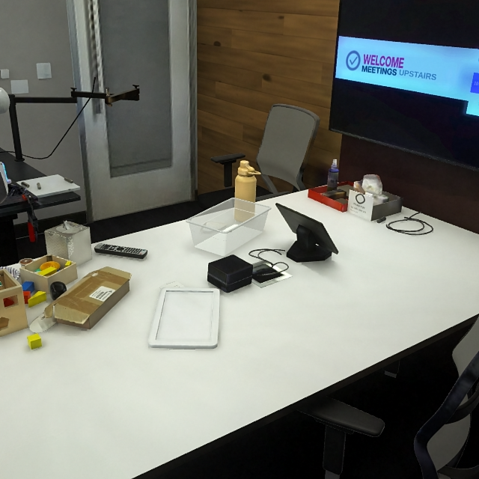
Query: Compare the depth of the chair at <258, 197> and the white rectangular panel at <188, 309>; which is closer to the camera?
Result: the white rectangular panel
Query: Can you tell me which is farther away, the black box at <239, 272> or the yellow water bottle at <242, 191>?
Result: the yellow water bottle
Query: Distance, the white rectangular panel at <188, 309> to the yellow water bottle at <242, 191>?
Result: 2.5ft
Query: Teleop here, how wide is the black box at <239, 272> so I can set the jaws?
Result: 0.6ft
